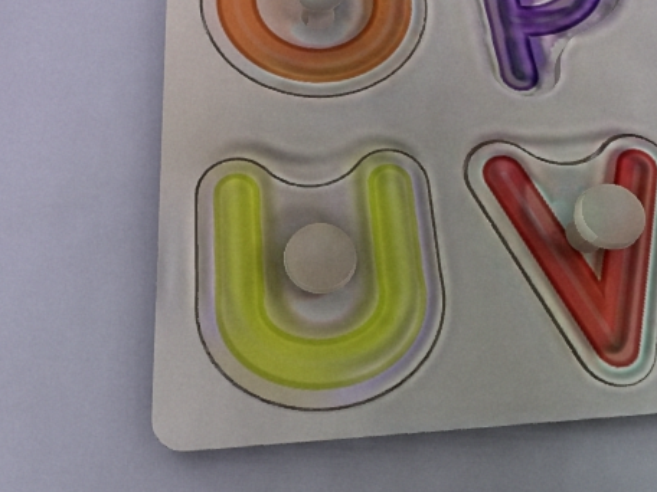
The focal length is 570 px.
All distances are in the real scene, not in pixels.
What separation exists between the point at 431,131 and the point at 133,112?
0.058 metres

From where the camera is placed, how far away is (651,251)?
100 millimetres

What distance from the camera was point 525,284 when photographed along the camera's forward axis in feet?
0.317

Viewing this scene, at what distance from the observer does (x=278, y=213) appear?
9.9 centimetres

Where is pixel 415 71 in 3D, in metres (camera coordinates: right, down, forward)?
(0.017, -0.034, 0.110)

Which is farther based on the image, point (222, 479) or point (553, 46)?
point (553, 46)

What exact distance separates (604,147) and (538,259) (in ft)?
0.099

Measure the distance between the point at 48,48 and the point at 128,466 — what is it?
83 mm

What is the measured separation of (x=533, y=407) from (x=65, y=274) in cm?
8.2

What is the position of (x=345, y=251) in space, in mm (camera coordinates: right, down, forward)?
(2, 1, 85)

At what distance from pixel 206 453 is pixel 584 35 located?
107mm

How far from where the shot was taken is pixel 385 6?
11.5 cm

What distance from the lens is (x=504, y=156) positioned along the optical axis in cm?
10.5

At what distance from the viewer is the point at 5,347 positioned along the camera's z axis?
96 mm

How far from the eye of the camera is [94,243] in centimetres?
10.2

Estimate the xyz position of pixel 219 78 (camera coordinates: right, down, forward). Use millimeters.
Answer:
(-20, -32, 107)

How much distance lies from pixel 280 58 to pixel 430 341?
0.197ft

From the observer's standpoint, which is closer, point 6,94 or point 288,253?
point 288,253

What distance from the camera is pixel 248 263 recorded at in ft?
0.313

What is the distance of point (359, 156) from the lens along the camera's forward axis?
10.3cm
